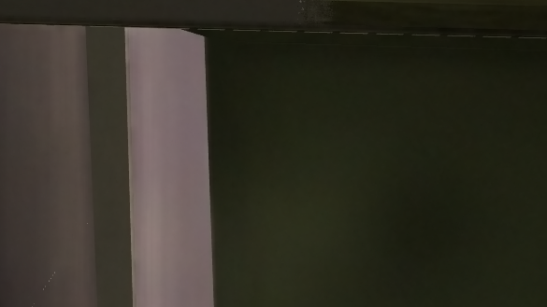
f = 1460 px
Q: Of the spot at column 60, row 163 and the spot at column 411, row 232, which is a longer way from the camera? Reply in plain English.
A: The spot at column 60, row 163, it's more distant.
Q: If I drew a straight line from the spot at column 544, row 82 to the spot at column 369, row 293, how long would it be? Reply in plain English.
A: Approximately 9.0 cm.
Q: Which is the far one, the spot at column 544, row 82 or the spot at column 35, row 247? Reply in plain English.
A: Looks like the spot at column 35, row 247.
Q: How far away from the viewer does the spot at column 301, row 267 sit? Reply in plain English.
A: About 46.1 cm.
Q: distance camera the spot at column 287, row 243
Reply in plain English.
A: The camera is 45.8 cm from the spot at column 287, row 243.
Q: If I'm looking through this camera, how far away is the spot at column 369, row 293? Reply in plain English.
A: 46.6 cm or so.
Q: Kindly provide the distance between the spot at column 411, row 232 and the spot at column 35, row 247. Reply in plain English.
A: I get 56.3 cm.
